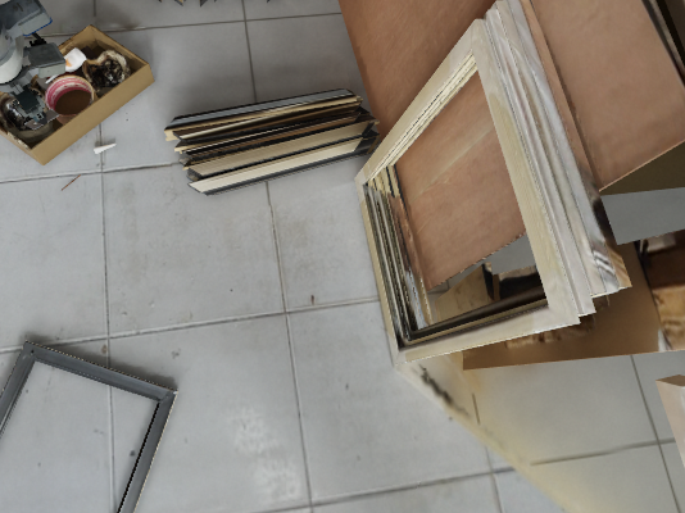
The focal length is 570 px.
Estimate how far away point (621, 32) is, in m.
0.538
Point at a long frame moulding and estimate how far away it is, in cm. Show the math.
Location: (200, 119)
Opposite edges: (168, 125), (352, 93)
Span in pixels = sqrt((352 - 168)**2 + (125 - 93)**2) = 187 px
Physical span ~ 34.4 cm
Distance from the camera = focal length * physical span / span in pixels = 570 * 34.4 / 187 = 104.9 cm
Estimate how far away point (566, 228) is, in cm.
56.6
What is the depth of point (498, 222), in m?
0.775
